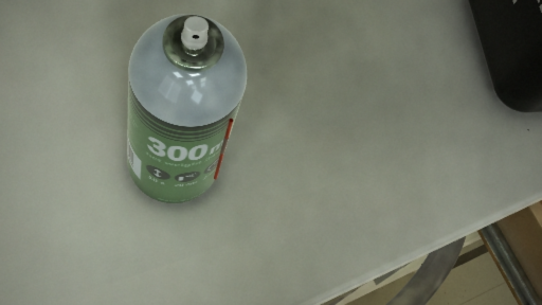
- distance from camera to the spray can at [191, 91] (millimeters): 394
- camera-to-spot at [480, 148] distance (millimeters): 601
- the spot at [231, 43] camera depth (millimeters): 407
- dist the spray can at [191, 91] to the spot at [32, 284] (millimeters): 199
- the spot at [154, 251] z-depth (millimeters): 526
